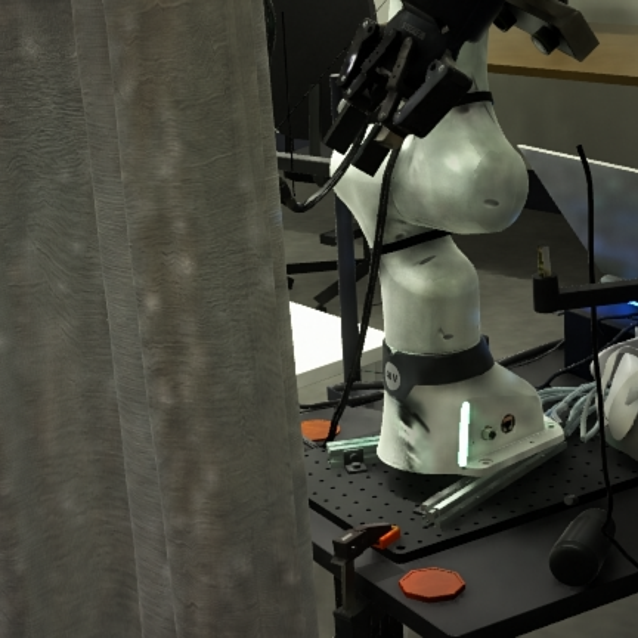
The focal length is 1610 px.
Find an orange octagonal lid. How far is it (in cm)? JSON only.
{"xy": [426, 587], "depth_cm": 168.8}
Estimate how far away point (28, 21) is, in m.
1.382
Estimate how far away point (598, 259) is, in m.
2.232
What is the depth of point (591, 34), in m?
1.216
